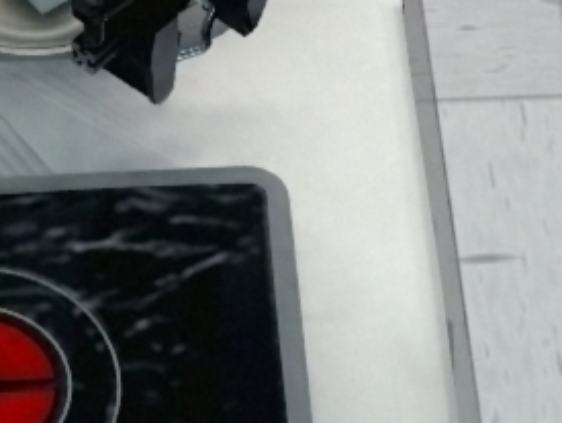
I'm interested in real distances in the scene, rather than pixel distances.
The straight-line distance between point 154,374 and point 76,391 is 0.025 metres.
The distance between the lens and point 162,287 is 0.923 metres.
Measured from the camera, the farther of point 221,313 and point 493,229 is point 493,229.
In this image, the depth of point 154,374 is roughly 0.903 metres.
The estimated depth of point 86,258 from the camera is 0.927 metres.
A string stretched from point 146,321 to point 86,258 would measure 0.031 metres.
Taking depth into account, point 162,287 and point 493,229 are 0.876 metres apart.
